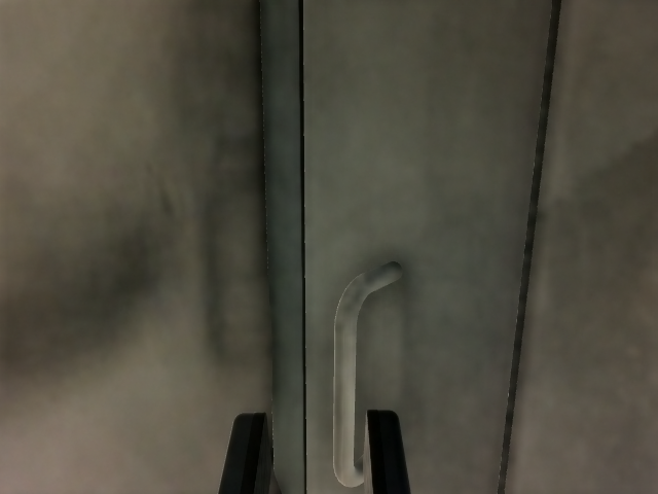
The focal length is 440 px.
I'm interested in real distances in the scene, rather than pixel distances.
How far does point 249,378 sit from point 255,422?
84 mm

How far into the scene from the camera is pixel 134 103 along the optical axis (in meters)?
0.12

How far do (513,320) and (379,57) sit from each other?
8.6cm

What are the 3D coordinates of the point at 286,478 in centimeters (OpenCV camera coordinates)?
(-1.9, 10.2, 19.3)

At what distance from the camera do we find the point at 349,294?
12.1 centimetres

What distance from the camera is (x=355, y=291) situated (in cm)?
12.1

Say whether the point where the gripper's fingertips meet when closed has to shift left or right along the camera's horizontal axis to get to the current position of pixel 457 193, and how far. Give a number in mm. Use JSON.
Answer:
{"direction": "right", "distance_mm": 40}

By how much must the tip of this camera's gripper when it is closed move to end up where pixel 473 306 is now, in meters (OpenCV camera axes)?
(0.045, -0.028, 0.024)

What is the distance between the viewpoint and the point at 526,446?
0.13 m

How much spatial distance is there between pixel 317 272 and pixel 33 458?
98 mm

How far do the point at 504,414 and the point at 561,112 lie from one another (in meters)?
0.09

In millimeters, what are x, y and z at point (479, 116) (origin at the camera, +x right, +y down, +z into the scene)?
(40, -35, 118)

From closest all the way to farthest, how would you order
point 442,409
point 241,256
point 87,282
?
point 87,282 → point 442,409 → point 241,256

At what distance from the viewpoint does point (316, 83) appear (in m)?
0.15

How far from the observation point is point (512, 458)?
5.17 inches

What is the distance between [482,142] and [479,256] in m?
0.03

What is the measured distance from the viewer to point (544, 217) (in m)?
0.11

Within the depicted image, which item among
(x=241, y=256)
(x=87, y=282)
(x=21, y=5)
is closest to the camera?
(x=21, y=5)

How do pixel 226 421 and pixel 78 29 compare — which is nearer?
pixel 78 29

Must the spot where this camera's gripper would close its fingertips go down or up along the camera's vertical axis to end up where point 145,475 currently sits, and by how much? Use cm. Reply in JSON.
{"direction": "down", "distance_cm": 3.0}

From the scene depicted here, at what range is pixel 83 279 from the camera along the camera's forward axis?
0.12 metres

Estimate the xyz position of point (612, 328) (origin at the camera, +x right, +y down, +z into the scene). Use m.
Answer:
(0.071, 0.020, 0.110)

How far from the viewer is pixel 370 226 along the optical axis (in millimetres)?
144

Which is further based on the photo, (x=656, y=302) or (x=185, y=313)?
(x=185, y=313)

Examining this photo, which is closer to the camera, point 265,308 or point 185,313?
point 185,313

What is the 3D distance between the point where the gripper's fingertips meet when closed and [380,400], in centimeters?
5.5
